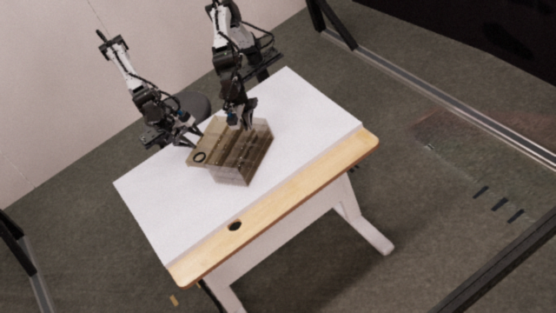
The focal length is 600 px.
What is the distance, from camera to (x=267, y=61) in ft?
7.905

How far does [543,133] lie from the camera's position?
8.395 ft

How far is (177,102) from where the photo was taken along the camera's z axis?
2.283m

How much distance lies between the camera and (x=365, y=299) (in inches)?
90.16

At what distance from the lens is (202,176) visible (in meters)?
2.100

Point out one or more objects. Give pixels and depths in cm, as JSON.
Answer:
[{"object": "clear brown box", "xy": [241, 150], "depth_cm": 197.5}]

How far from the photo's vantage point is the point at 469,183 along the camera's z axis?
2502 mm

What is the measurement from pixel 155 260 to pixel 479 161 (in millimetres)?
1525

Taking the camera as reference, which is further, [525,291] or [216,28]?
[525,291]

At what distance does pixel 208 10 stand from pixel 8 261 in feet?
6.195

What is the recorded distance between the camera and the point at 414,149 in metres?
2.729

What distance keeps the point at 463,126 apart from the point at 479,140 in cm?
11.8

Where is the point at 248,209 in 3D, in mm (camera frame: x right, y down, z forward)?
(-95, 172, 1953)

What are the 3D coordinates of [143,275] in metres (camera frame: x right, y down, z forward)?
(-0.614, 0.542, 2.730)

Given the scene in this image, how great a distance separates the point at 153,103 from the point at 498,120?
155.7 cm

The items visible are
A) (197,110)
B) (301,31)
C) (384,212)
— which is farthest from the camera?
(301,31)

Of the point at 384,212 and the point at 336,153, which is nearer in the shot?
the point at 336,153

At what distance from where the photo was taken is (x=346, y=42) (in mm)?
3313
